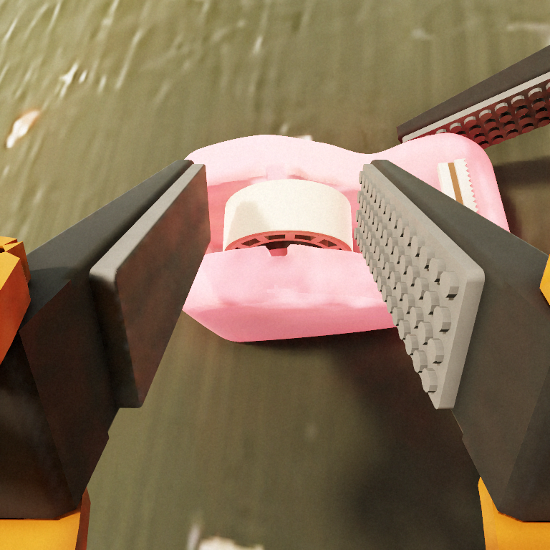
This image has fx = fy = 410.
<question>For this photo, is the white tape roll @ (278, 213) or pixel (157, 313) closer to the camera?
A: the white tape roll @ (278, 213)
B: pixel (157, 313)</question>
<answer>B: pixel (157, 313)</answer>
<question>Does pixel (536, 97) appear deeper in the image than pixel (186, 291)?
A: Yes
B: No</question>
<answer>A: Yes</answer>
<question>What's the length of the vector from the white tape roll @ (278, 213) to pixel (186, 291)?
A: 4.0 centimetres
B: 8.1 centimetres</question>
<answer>A: 4.0 centimetres</answer>
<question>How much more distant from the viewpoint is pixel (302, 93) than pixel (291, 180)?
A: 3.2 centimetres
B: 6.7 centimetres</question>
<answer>B: 6.7 centimetres</answer>
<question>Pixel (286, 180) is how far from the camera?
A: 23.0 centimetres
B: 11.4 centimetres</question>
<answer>B: 11.4 centimetres</answer>
